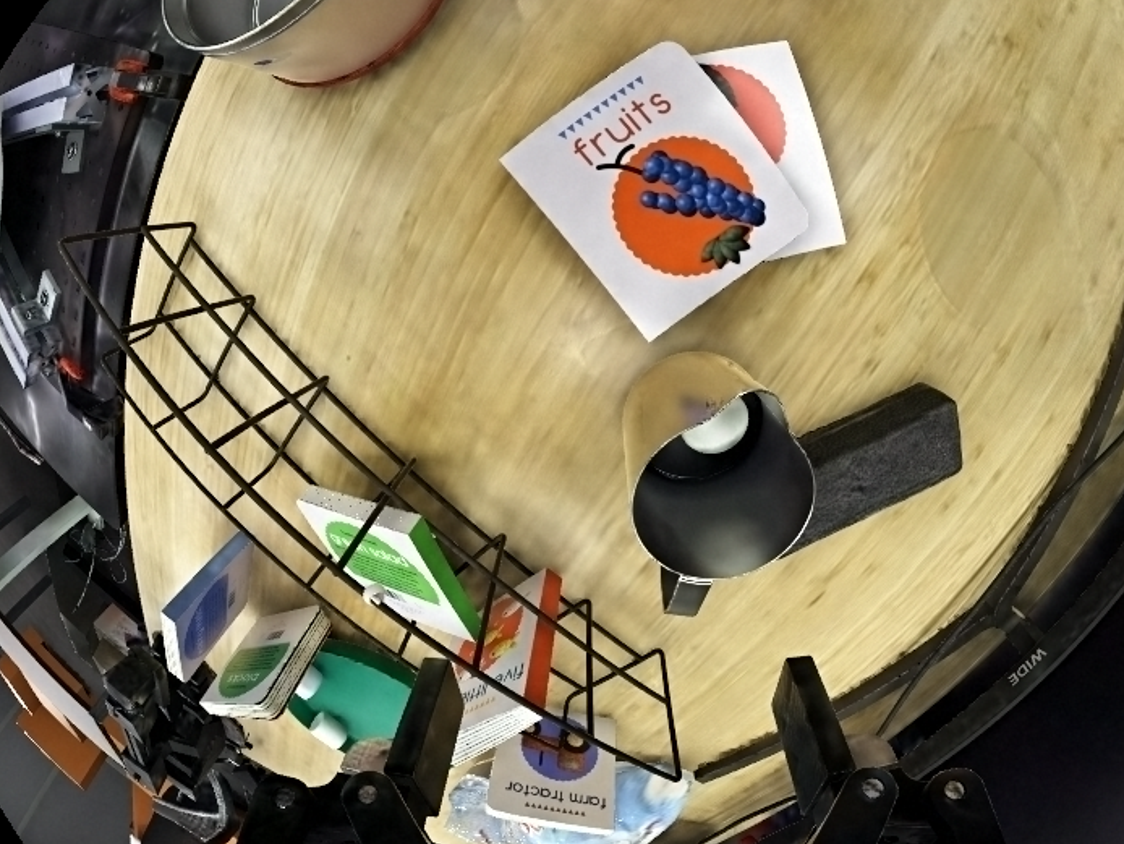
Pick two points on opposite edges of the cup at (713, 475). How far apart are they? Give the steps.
Actual span ≈ 10.1 cm
Edge pixels: (670, 356), (750, 573)
Span in pixels = √((750 - 670)² + (573 - 356)²) = 231 px
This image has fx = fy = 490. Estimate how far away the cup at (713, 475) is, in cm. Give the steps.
Depth = focal length × actual span / span in pixels = 490 × 10.1 / 231 = 21.4 cm
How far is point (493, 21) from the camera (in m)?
0.17
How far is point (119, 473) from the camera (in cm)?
29.9
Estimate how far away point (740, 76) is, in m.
0.17
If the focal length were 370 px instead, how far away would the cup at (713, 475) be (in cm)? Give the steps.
Depth = focal length × actual span / span in pixels = 370 × 10.1 / 231 = 16.2 cm
